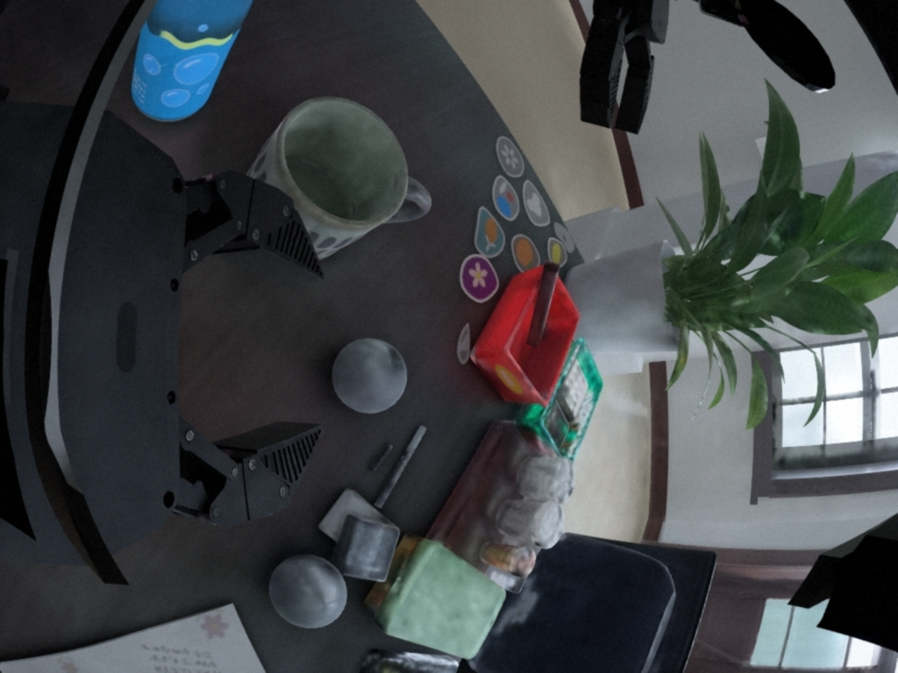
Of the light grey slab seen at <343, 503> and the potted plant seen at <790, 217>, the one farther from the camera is the potted plant.
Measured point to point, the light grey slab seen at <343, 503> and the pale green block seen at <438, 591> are 12 centimetres apart.
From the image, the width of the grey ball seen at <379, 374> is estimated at 5 centimetres.
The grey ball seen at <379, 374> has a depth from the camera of 27 centimetres.
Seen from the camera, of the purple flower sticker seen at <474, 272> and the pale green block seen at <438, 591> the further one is the purple flower sticker.
